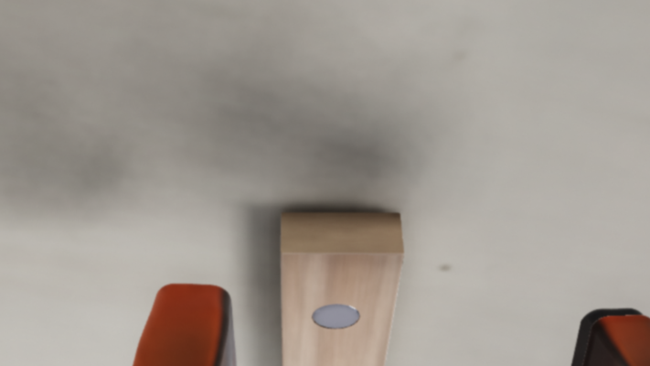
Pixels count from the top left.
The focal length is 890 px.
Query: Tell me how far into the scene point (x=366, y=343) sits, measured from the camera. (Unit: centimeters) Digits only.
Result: 15
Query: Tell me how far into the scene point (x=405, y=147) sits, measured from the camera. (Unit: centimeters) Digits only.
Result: 12
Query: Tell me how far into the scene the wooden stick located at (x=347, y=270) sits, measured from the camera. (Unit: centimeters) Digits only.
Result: 13
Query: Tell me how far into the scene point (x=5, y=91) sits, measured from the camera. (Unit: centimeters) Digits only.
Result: 11
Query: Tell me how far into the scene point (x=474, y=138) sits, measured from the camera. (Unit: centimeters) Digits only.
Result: 12
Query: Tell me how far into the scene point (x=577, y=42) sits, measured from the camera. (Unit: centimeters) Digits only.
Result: 11
